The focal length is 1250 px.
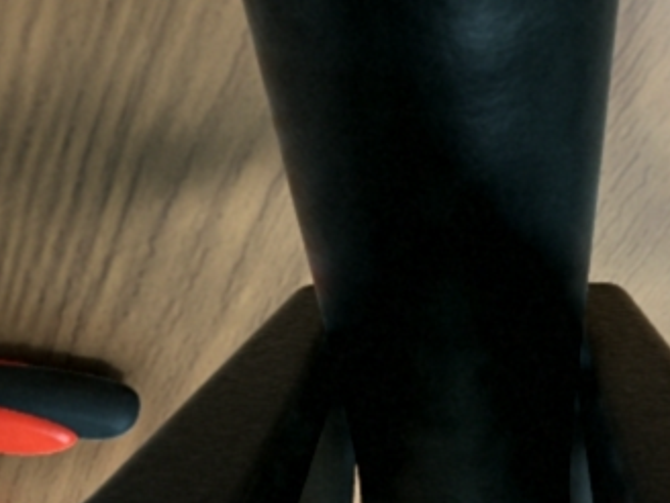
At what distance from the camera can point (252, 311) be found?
0.248 meters

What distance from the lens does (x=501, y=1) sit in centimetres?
5.1

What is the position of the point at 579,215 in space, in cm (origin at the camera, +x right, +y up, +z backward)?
(1.3, 0.2, -6.4)

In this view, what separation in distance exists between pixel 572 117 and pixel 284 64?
1.3 cm

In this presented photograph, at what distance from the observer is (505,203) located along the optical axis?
0.060m

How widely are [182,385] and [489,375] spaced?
0.202 metres

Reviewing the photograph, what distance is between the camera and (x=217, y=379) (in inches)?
2.80

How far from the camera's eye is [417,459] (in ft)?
0.258

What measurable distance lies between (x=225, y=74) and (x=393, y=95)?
152mm

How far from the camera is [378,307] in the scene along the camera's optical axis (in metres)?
0.067

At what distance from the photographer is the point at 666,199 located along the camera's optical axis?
0.216 meters

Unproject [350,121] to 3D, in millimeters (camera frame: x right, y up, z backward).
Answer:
(1, 6, -57)

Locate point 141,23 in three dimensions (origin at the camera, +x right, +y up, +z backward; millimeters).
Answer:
(-29, 35, -198)

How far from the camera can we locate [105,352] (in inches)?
10.26

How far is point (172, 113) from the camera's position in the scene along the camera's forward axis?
0.692 feet
